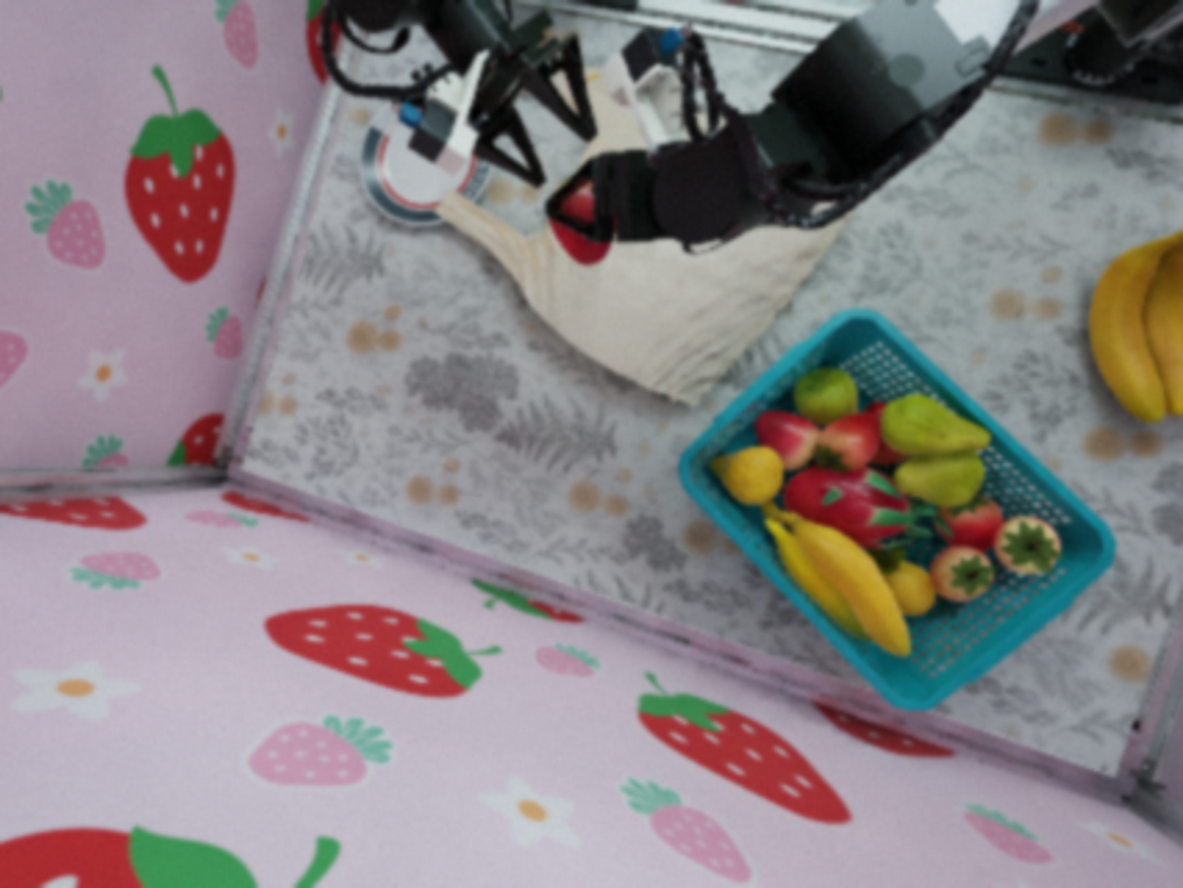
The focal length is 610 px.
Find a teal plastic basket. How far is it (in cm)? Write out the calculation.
Location: (1098, 542)
Edge pixels: (765, 372), (1024, 642)
Size in the image = √((1024 − 765)² + (642 − 372)²) = 374 px
Physical size ≈ 35.4 cm
Distance from the camera = focal length × physical size / size in the image = 610 × 35.4 / 374 = 57.7 cm
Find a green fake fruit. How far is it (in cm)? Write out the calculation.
Location: (928, 423)
Edge pixels: (935, 399), (935, 452)
Size in the image = 452 − 399 = 53 px
Physical size ≈ 5.2 cm
Distance from the camera = focal length × physical size / size in the image = 610 × 5.2 / 53 = 59.8 cm
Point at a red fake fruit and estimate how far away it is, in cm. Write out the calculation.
Location: (776, 437)
Edge pixels: (787, 414), (787, 468)
Size in the image = 468 − 414 = 54 px
Physical size ≈ 6.2 cm
Distance from the camera = focal length × physical size / size in the image = 610 × 6.2 / 54 = 70.0 cm
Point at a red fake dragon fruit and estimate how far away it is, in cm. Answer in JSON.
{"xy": [851, 495], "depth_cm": 63.4}
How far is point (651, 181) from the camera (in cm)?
45.3
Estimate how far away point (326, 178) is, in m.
0.85
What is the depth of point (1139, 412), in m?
0.62
